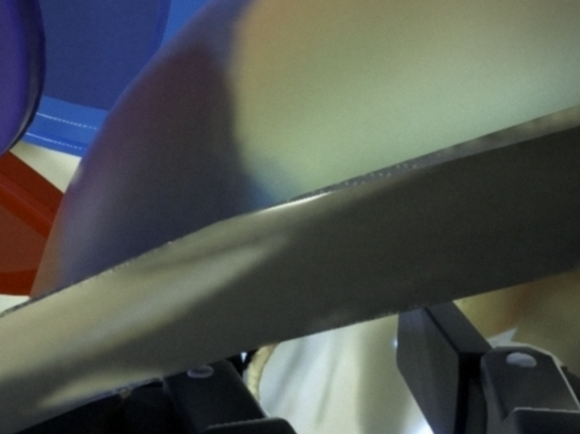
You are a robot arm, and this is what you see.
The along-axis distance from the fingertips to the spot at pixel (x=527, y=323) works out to 6 cm.
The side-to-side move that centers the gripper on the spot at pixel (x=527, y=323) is 8 cm to the right.
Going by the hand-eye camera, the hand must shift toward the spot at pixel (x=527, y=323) down.
